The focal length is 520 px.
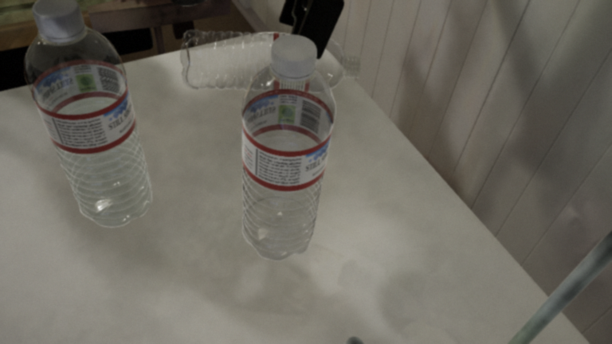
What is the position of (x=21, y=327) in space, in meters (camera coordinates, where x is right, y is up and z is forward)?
(-0.210, -0.115, 0.383)

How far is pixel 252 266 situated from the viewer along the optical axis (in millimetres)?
432

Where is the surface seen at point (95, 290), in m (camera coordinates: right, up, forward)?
(-0.166, -0.093, 0.407)

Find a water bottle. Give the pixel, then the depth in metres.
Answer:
(93, 146), 0.367 metres

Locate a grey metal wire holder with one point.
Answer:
(551, 308)

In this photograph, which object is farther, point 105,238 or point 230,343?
point 105,238

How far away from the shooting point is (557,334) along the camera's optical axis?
16.24 inches

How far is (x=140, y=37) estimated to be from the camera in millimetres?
692

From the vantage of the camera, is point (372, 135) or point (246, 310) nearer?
point (246, 310)

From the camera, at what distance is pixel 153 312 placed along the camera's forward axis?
39.8 centimetres

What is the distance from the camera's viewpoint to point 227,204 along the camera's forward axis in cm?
47.3

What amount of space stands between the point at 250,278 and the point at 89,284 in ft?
0.416

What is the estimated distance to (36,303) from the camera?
39.6 cm

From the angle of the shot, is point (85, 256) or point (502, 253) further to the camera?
point (502, 253)

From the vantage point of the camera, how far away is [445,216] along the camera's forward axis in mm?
484

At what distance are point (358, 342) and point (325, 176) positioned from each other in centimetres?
36.1

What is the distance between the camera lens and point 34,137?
509 mm

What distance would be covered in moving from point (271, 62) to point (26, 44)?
455 mm

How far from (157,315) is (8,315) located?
11.0 cm
